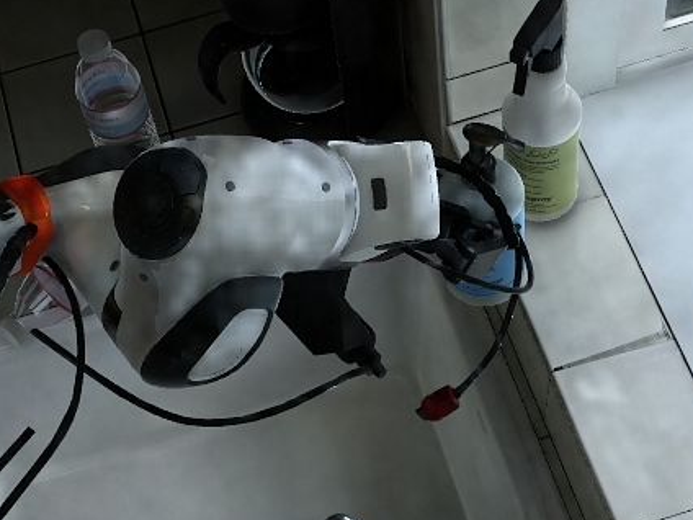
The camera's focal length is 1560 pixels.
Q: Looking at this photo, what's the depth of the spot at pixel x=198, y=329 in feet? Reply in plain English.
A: It's roughly 3.2 feet from the lens.
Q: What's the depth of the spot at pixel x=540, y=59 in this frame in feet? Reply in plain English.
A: It's 4.0 feet away.
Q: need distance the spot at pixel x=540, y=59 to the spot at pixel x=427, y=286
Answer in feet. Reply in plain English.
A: approx 1.2 feet
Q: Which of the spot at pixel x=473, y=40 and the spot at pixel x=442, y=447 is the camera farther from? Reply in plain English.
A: That's the spot at pixel x=442, y=447.
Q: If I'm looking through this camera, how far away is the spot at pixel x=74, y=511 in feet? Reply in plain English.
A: Depth: 5.4 feet.
